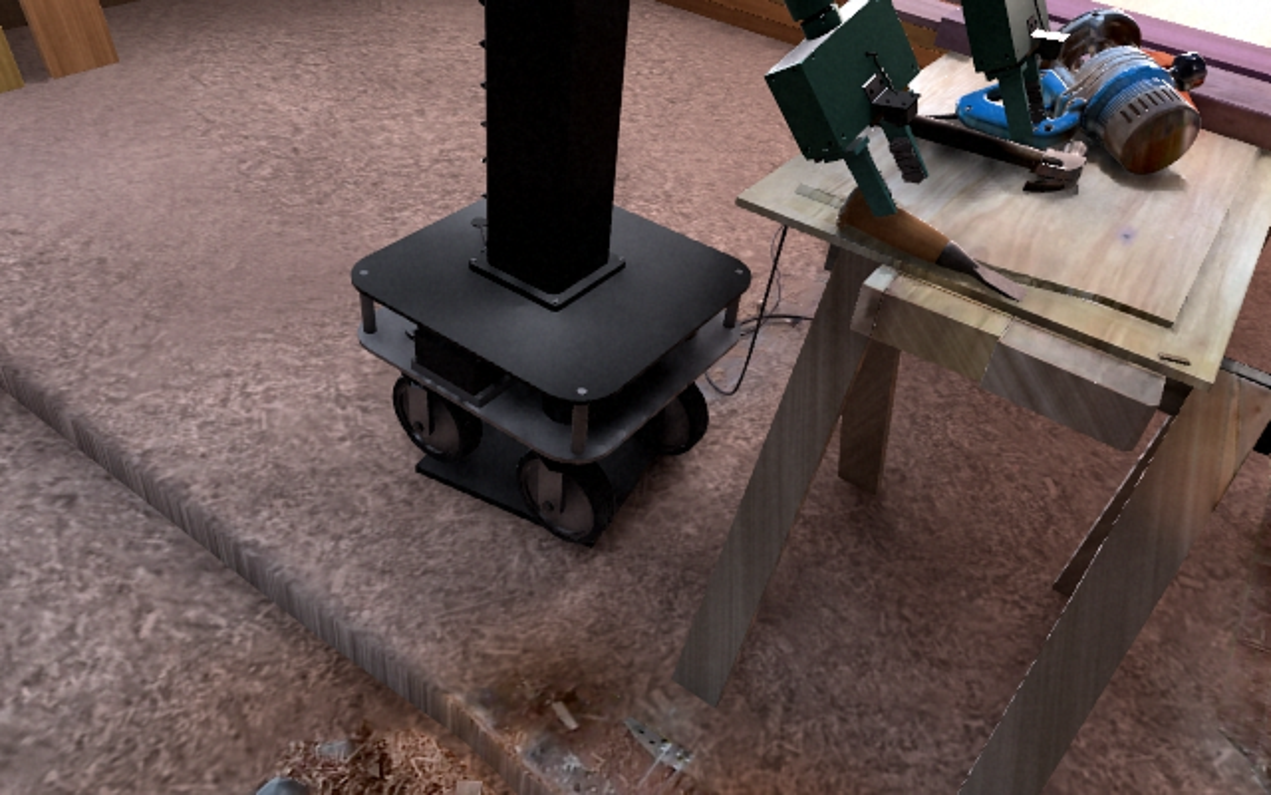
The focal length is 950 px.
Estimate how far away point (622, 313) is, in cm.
138.4
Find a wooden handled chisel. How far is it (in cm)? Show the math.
Position in the image: (856, 209)
Edge pixels: (842, 204), (1024, 296)
Size in pixels = sqrt((1024 - 842)^2 + (296 - 204)^2) = 204 px
Physical size ≈ 19.7 cm
Depth = focal length * physical size / size in pixels = 950 * 19.7 / 204 = 91.7 cm
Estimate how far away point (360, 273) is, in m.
1.402
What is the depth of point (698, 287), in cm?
145.6
